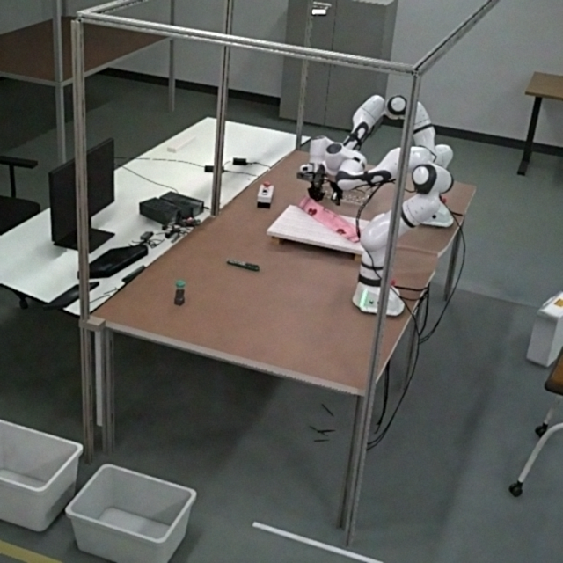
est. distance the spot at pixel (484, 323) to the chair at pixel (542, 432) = 1.11 m.
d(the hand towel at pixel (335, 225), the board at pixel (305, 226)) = 0.15 m.
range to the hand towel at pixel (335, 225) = 4.47 m.
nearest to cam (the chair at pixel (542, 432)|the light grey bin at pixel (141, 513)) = The light grey bin.
